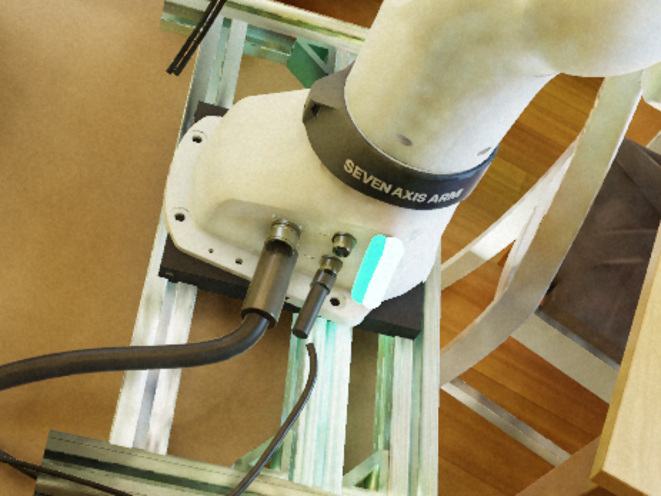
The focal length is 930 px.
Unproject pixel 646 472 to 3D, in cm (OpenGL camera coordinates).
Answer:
(24.9, -17.8, -75.3)

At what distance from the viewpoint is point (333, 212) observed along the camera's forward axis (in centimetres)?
64.6

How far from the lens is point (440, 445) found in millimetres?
1571

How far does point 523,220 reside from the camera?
1.532 meters

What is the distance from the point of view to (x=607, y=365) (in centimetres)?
117.3

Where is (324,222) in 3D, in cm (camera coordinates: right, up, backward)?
(-0.5, 1.8, -65.2)

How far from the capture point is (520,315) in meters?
1.192

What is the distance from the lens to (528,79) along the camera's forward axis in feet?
1.738

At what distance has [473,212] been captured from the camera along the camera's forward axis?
1898 millimetres

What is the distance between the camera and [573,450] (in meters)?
1.649

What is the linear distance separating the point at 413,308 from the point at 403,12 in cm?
25.3

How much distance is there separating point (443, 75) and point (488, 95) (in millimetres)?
29

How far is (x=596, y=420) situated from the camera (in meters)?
1.701

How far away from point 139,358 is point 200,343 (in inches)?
1.69

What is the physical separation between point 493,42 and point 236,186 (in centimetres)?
23.2

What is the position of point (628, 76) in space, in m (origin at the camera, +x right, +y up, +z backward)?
(0.280, 0.161, -0.909)

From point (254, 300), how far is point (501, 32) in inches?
10.13

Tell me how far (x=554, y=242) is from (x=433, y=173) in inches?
20.04
